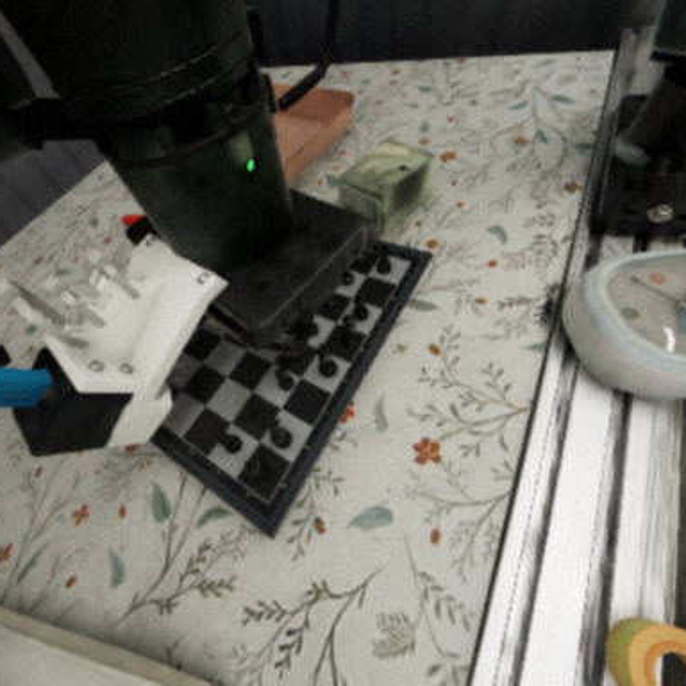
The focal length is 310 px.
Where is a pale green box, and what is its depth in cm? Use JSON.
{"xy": [381, 195], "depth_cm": 28.6}
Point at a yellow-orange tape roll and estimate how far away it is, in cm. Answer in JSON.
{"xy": [638, 654], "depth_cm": 13.7}
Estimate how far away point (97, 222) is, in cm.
46.2
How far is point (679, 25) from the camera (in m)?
0.210
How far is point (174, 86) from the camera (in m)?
0.076
